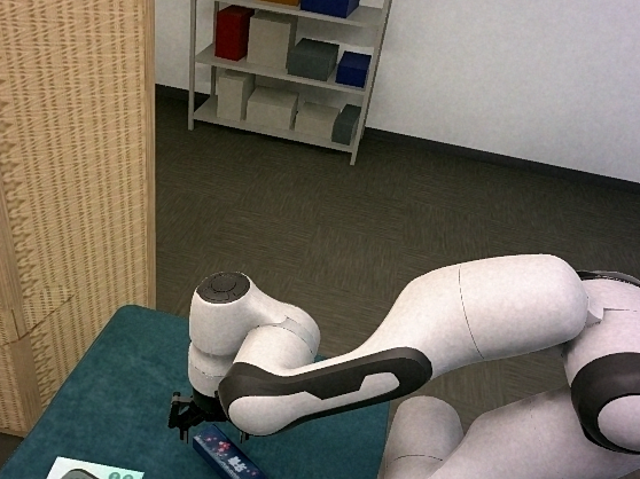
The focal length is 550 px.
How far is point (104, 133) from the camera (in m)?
1.541
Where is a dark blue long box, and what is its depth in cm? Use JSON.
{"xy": [221, 452], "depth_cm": 110.7}
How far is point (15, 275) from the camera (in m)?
1.521
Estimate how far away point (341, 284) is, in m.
2.769
